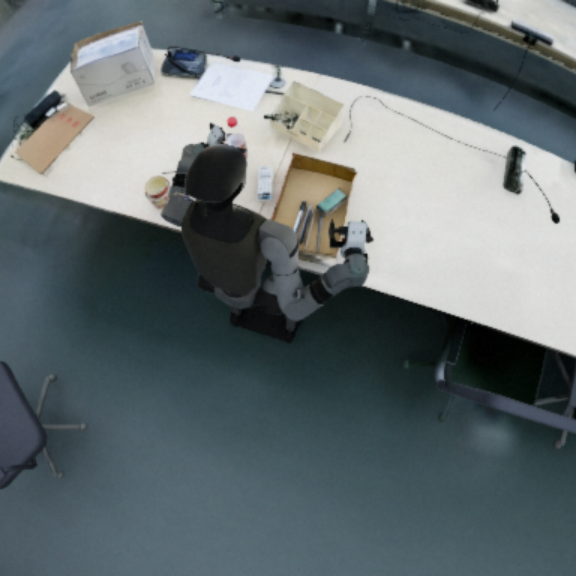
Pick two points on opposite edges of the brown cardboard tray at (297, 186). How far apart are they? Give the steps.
Physical size ≈ 23.4 cm
Edges: (277, 201), (346, 218)
Size in the image = √((346 − 277)² + (218 − 201)²) = 71 px
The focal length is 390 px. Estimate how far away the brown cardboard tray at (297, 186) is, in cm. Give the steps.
Distance = focal length × physical size ÷ size in the image = 390 × 23.4 ÷ 71 = 128.5 cm
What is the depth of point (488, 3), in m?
1.70
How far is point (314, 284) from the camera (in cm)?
98.6
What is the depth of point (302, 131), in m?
1.36
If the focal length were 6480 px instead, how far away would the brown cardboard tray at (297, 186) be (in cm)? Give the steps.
Distance = focal length × physical size ÷ size in the image = 6480 × 23.4 ÷ 71 = 2135.7 cm
